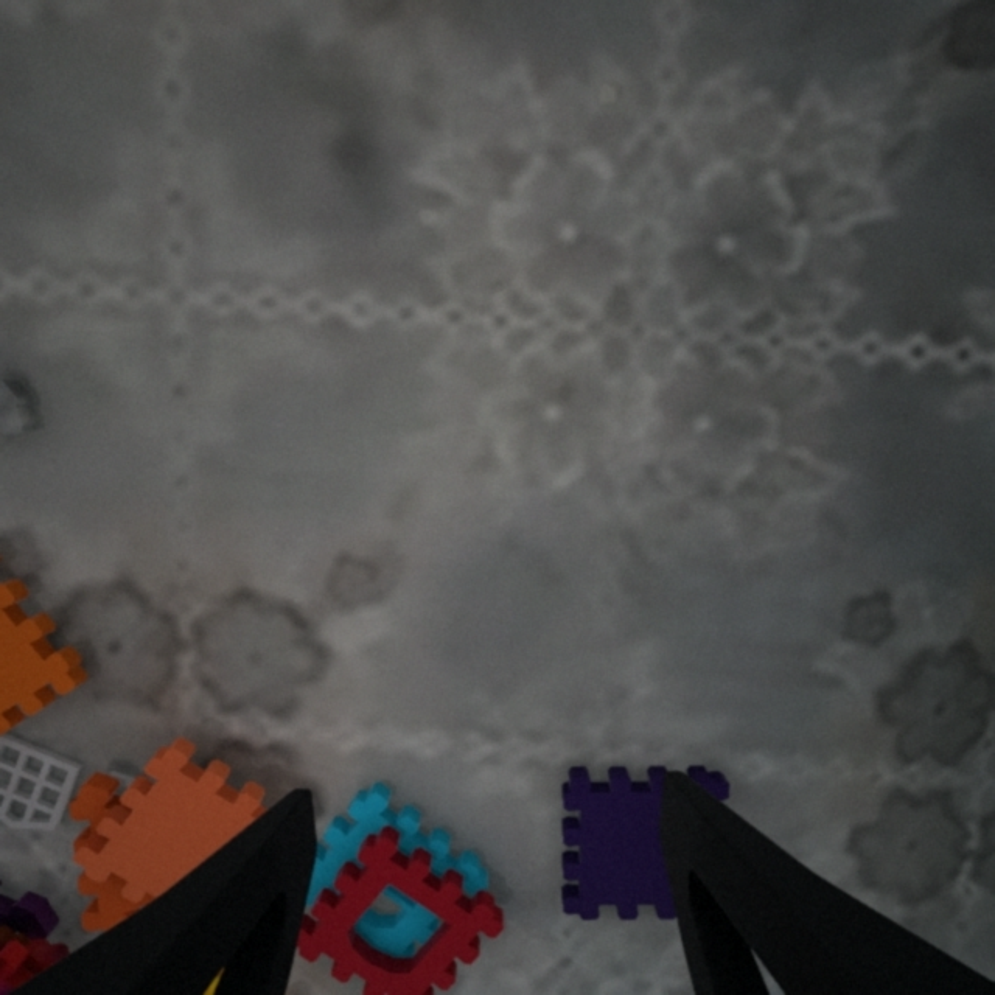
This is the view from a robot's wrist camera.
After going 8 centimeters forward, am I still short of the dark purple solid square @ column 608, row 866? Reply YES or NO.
NO.

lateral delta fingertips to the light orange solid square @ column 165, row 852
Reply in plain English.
Measured sideways from the fingers, the position of the light orange solid square @ column 165, row 852 is 8.9 centimeters to the left.

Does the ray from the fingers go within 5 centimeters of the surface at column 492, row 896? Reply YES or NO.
NO.

